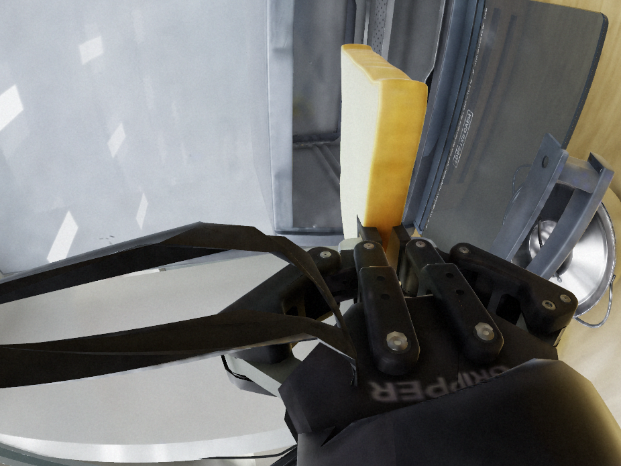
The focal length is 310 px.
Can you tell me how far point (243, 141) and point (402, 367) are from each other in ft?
2.020

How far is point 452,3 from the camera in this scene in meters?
0.200

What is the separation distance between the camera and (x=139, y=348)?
0.021 meters

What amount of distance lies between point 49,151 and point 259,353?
2.348 feet

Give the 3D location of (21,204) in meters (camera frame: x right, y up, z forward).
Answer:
(-0.727, 0.077, 0.538)

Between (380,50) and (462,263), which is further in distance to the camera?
(380,50)

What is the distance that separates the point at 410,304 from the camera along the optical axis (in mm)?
94

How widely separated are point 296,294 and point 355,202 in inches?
3.21

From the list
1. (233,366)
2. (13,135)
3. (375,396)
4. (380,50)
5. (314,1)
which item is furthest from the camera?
(13,135)

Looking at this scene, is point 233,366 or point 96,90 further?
point 96,90

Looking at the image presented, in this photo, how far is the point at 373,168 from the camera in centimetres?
12.4

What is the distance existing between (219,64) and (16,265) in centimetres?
86.5

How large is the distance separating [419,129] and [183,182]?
63.4cm

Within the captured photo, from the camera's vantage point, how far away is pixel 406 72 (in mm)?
328

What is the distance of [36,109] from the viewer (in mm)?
416

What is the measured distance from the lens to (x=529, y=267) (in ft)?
0.641

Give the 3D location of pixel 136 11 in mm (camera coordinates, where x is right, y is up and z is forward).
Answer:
(-296, 376, 373)

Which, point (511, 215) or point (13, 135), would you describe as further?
point (13, 135)

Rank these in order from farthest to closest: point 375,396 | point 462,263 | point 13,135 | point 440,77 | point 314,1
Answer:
point 13,135
point 314,1
point 440,77
point 462,263
point 375,396

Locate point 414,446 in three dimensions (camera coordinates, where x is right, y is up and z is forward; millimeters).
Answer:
(14, -29, 34)

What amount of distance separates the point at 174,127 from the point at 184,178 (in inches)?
5.00

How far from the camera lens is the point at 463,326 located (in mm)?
74

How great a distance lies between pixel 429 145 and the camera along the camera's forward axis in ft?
1.003
